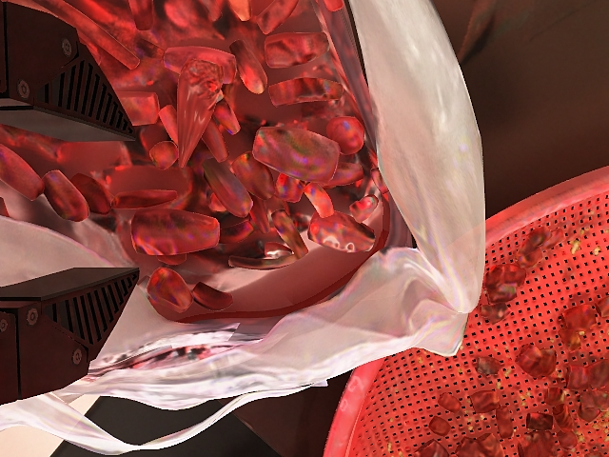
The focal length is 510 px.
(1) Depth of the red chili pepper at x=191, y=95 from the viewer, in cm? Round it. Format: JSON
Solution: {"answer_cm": 24}
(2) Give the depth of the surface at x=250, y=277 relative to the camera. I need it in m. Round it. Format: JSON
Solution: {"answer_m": 0.28}
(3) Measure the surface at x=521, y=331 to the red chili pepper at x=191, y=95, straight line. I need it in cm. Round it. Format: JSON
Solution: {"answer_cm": 28}
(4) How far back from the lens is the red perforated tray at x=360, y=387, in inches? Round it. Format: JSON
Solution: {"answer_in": 12}
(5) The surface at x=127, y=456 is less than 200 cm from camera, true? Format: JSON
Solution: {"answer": true}
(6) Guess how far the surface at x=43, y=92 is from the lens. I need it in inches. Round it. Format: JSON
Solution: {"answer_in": 6}
